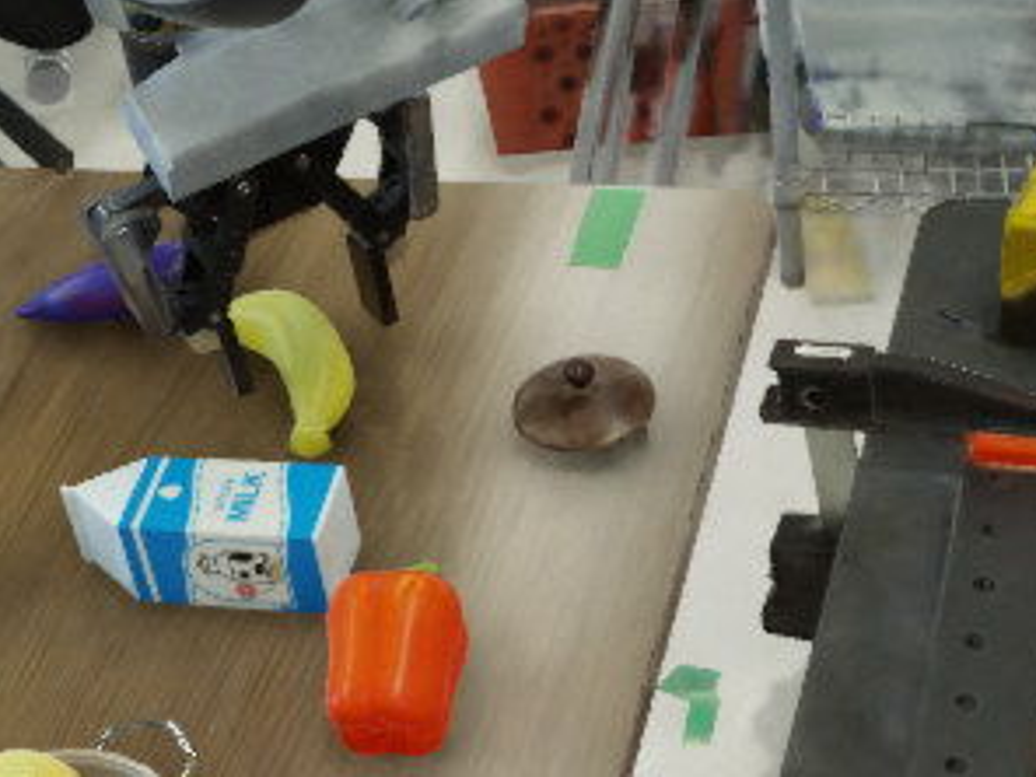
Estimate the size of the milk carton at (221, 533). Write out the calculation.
Actual size ≈ 11.0 cm
Endpoints: (73, 527), (360, 540)
Size in pixels = √((360 − 73)² + (540 − 527)²) = 287 px
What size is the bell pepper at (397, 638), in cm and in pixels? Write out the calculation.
Actual size ≈ 6.0 cm
Endpoints: (397, 571), (397, 752)
Size in pixels = 752 − 571 = 181 px
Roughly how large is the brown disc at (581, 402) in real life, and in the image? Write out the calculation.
Actual size ≈ 5.4 cm
Endpoints: (515, 402), (657, 402)
Size in pixels = 657 − 515 = 142 px
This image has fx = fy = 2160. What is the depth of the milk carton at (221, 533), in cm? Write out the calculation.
Distance = focal length × actual size ÷ size in pixels = 2160 × 11.0 ÷ 287 = 82.8 cm
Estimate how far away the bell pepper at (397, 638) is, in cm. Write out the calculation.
Distance = focal length × actual size ÷ size in pixels = 2160 × 6.0 ÷ 181 = 71.6 cm
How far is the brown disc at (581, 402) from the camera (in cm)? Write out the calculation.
Distance = focal length × actual size ÷ size in pixels = 2160 × 5.4 ÷ 142 = 82.1 cm
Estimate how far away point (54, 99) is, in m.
2.535
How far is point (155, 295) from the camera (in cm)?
82.4
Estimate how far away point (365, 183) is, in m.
1.007
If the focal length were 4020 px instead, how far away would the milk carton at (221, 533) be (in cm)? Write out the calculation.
Distance = focal length × actual size ÷ size in pixels = 4020 × 11.0 ÷ 287 = 154.1 cm
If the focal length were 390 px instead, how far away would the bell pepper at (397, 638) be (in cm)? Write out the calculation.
Distance = focal length × actual size ÷ size in pixels = 390 × 6.0 ÷ 181 = 12.9 cm
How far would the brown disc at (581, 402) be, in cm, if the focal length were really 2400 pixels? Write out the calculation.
Distance = focal length × actual size ÷ size in pixels = 2400 × 5.4 ÷ 142 = 91.3 cm
